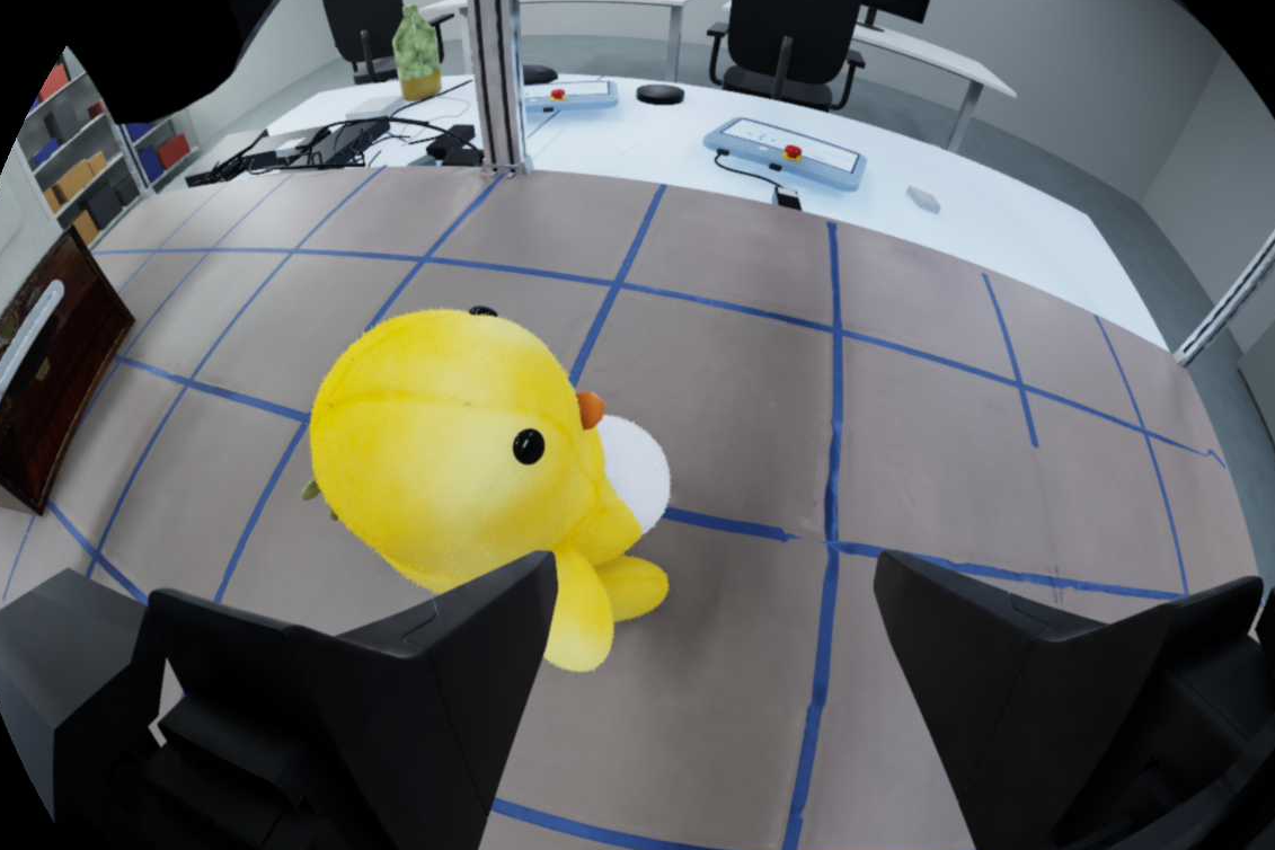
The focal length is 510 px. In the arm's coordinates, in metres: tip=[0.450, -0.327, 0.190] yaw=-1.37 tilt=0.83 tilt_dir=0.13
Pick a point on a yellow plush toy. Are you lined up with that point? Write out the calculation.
Yellow plush toy: pixel (410, 423)
Where the gripper would land if lowered vertically: (663, 684)
Gap right in the image ≈ -0.095 m
Gap up in the image ≈ 0.052 m
Image right, in the arm's axes = (cos(yaw), sin(yaw)) = (cos(-1.37), sin(-1.37)) = (0.199, -0.980)
Image up, in the arm's axes = (-sin(yaw), cos(yaw)) = (0.980, 0.199)
Move = gap right × image right + gap up × image up = -0.095 × (0.199, -0.980) + 0.052 × (0.980, 0.199) = (0.032, 0.103) m
Goal = tip + move = (0.450, -0.327) + (0.032, 0.103) = (0.482, -0.224) m
Distance to move = √(0.032² + 0.103²) = 0.108 m
Lined up (within 0.02 m)? 0.108 ≥ 0.02, so no
